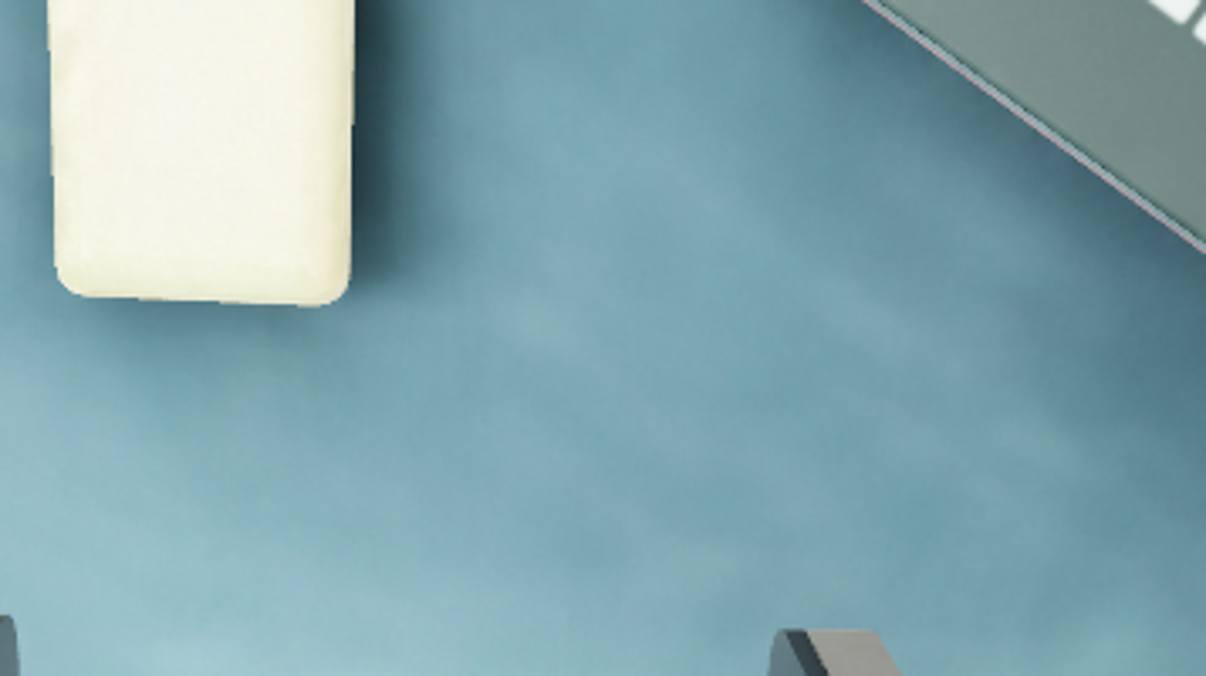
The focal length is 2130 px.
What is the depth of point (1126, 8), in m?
0.178
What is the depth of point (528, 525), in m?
0.212
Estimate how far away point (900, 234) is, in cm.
20.2
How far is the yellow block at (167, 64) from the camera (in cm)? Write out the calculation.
True size ~ 2.6 cm
Endpoints: (51, 64), (350, 64)
Size in the image = 350 - 51 = 299 px
Depth = focal length * true size / size in the image = 2130 * 2.6 / 299 = 18.5 cm
